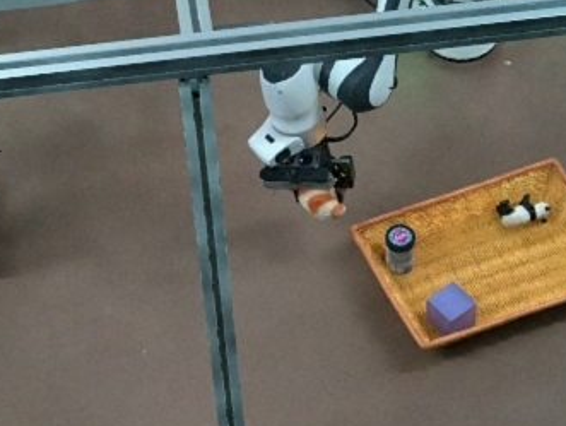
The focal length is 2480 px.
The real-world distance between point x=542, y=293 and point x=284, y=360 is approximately 46 cm.
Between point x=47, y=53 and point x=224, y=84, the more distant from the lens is point x=224, y=84.
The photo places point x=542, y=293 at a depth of 428 cm.
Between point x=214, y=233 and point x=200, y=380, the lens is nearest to point x=214, y=233.
